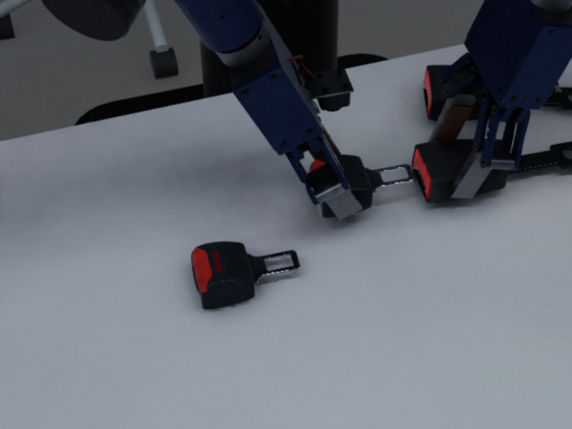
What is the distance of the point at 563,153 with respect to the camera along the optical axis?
3.502ft

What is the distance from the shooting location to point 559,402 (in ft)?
2.922

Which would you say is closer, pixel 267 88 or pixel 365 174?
pixel 267 88

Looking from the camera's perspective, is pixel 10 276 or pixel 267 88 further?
pixel 10 276

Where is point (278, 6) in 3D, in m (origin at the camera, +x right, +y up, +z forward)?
(-0.008, 0.215, 1.206)

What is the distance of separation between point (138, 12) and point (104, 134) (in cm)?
38.2

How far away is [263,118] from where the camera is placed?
86.5cm

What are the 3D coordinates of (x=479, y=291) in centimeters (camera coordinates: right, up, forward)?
(16.0, -6.4, 96.2)

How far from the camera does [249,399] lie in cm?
89.6

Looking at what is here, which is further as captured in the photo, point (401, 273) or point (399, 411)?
point (401, 273)

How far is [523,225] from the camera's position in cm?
101.0

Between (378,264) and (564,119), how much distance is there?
25.4 centimetres

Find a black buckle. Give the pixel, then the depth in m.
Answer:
(214, 283), 0.934 m

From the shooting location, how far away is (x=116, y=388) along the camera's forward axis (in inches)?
35.61

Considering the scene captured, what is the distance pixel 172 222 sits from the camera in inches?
40.08

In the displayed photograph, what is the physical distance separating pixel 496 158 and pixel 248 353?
0.254 meters

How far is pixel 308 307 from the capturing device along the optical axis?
3.129ft

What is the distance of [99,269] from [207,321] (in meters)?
0.109
